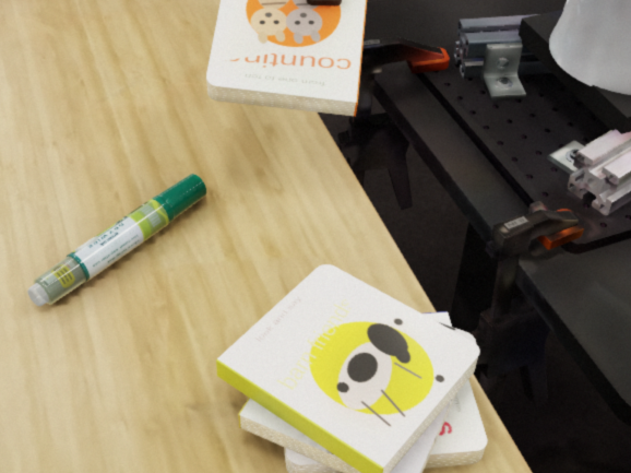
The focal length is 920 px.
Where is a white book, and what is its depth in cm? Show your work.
Position in the image: (274, 30)
Edge pixels: (215, 29), (362, 45)
Span in the image = sqrt((362 - 215)^2 + (45 - 29)^2) = 148 px
True span ≈ 8.9 cm
Depth = focal length * true span / span in the image = 920 * 8.9 / 148 = 55.3 cm
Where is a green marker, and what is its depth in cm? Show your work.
Position in the image: (131, 231)
Edge pixels: (31, 300), (163, 207)
Span in the image = sqrt((163 - 31)^2 + (300 - 207)^2) = 161 px
True span ≈ 9.9 cm
Depth = focal length * true span / span in the image = 920 * 9.9 / 161 = 56.6 cm
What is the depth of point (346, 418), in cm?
42.8
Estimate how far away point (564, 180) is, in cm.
82.5
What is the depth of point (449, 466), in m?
0.456
